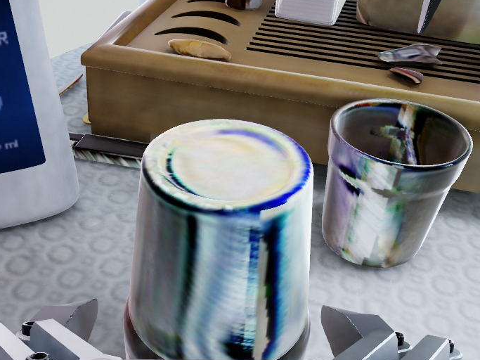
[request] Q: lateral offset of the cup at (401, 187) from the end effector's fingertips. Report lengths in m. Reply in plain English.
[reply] 0.094 meters to the right, approximately.
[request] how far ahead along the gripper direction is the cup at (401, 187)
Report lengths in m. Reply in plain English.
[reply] Approx. 0.044 meters.
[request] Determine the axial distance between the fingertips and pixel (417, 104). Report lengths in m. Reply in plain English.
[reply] 0.094 meters or so.
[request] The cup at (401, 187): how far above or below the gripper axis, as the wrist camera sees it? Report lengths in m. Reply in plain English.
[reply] It's 0.045 meters up.
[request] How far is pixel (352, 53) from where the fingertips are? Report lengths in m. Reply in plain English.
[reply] That's about 0.242 meters.
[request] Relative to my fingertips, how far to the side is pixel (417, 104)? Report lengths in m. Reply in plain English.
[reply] That's 0.117 meters to the right.
